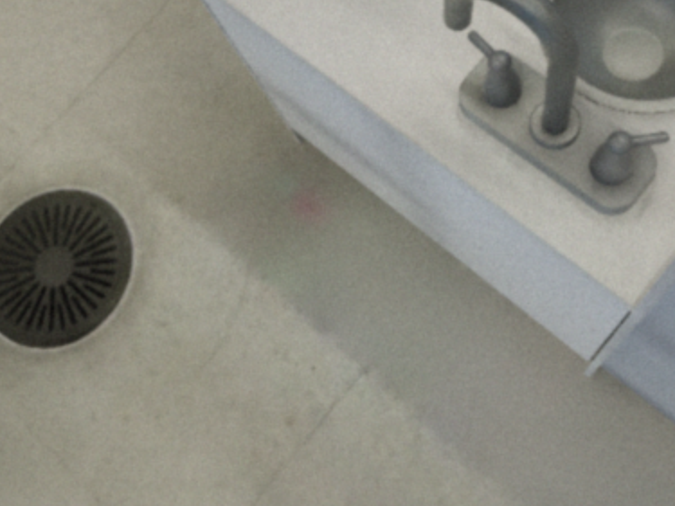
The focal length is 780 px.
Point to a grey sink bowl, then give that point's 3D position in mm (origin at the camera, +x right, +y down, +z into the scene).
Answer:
(654, 47), at (269, -175, 638)

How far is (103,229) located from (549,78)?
2.677ft

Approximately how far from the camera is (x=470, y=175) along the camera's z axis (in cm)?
58.2

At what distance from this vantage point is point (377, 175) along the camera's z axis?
88.2 cm

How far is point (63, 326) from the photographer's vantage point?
3.679ft

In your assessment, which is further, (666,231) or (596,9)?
(596,9)

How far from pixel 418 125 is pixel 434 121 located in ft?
0.042

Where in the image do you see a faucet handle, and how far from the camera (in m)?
(620, 159), 0.510 m

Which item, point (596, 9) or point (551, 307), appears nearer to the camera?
point (596, 9)

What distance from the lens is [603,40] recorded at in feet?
2.127

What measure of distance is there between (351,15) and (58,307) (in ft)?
2.258

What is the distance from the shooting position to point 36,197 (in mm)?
1180

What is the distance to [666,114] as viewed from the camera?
22.07 inches

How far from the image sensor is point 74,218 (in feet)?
3.805

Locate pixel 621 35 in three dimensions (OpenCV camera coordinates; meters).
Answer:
(0.244, -0.187, 0.647)

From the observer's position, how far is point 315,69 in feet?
2.074

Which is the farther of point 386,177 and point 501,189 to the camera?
point 386,177

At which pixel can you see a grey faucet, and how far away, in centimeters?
(459,6), 48.2 centimeters

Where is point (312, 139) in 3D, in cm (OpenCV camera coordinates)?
(-3.1, -14.6, 100.7)

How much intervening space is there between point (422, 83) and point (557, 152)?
123 millimetres
